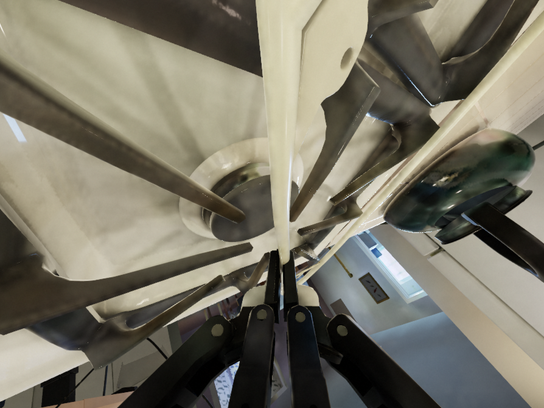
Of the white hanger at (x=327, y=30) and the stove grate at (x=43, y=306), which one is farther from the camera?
The stove grate.
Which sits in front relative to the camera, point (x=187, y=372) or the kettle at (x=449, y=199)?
Point (x=187, y=372).
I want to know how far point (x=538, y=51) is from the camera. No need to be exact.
0.15 m.
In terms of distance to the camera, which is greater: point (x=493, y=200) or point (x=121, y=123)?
Point (x=493, y=200).
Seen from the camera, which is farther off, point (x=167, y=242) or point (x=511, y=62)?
Point (x=167, y=242).
